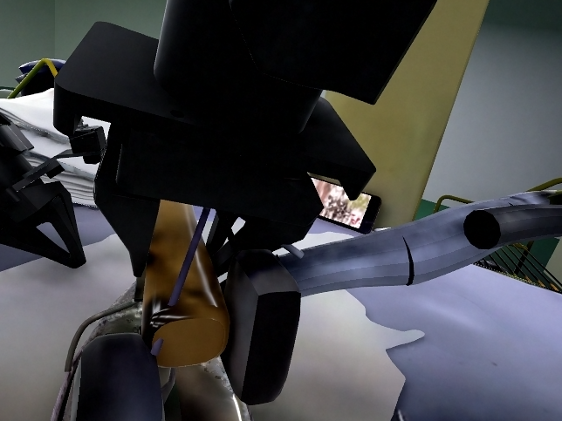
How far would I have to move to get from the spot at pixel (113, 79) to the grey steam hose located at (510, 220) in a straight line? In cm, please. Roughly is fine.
Somewhere around 15 cm.
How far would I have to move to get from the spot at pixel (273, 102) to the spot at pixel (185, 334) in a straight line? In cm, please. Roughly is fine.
Somewhere around 8 cm.
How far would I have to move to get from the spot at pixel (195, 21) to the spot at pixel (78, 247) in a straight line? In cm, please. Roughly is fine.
Somewhere around 33 cm.
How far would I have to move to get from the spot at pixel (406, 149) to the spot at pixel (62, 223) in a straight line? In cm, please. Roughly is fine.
Somewhere around 58 cm.
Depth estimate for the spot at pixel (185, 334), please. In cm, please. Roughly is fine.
It's about 12 cm away.
